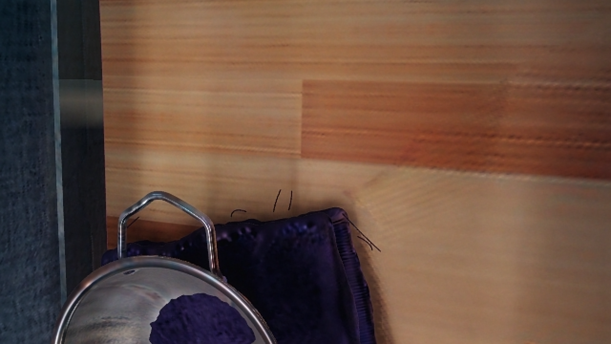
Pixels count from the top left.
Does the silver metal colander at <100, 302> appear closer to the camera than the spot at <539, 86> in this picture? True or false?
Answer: false
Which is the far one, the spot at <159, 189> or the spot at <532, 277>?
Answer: spot at <159, 189>
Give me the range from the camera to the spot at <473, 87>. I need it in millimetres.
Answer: 186
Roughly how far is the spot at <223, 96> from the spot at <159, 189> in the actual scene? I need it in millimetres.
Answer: 49
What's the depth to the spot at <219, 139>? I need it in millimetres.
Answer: 219
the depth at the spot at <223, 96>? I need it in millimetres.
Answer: 216
